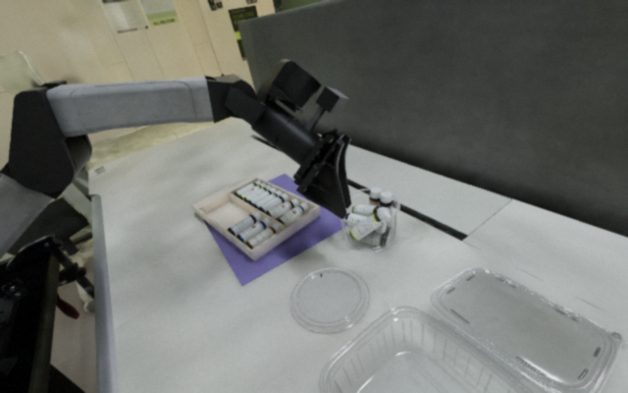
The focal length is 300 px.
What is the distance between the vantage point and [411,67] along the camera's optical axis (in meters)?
0.702

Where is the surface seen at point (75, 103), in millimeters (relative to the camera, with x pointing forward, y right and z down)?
(361, -289, -112)

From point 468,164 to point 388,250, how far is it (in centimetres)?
31.6

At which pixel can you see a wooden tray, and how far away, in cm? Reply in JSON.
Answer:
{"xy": [214, 211], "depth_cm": 75.8}

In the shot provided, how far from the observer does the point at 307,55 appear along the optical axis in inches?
39.87

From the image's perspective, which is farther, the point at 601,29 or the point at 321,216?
the point at 321,216

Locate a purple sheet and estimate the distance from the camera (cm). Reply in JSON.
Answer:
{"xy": [258, 267], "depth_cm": 56.0}

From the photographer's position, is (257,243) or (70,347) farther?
(70,347)

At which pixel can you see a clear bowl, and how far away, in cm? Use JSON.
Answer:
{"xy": [366, 240], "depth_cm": 52.7}

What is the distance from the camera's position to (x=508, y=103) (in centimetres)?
56.4

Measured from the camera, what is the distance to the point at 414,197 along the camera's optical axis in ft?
2.175

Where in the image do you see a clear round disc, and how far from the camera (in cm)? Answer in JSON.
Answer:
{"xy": [320, 305], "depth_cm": 46.2}

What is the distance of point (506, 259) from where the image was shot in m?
0.478

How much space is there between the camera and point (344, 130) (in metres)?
1.021

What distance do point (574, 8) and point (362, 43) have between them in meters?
0.455

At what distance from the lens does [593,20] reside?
0.426 meters

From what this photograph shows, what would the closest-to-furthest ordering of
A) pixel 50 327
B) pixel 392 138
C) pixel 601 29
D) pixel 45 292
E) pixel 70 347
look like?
pixel 601 29 → pixel 50 327 → pixel 45 292 → pixel 392 138 → pixel 70 347

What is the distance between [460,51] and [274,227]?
1.686 feet

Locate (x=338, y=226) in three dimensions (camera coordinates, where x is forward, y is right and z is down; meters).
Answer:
(0.624, 0.050, 0.062)

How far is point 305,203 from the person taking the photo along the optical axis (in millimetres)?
673

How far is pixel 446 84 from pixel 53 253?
0.964 m
